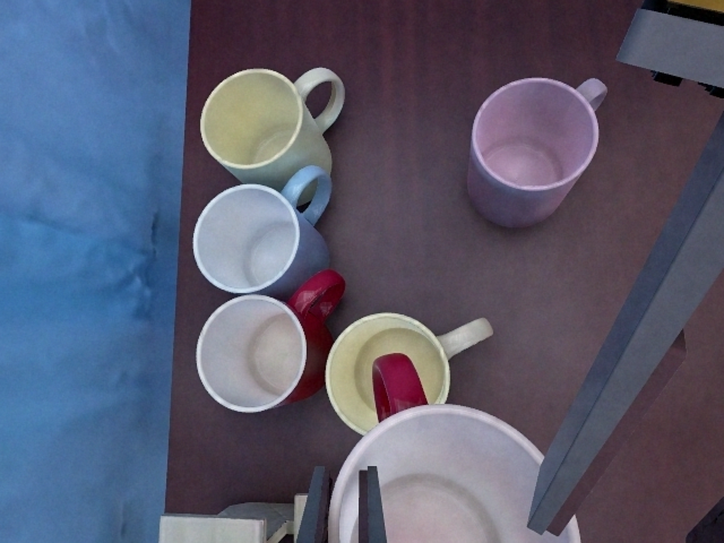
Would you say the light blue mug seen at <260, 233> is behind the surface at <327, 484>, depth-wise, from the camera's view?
Yes

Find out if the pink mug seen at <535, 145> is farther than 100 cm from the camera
No

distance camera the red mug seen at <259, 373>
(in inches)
16.7 in from the camera.

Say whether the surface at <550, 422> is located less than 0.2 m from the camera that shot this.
No

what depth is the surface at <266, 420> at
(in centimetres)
42.5 cm.

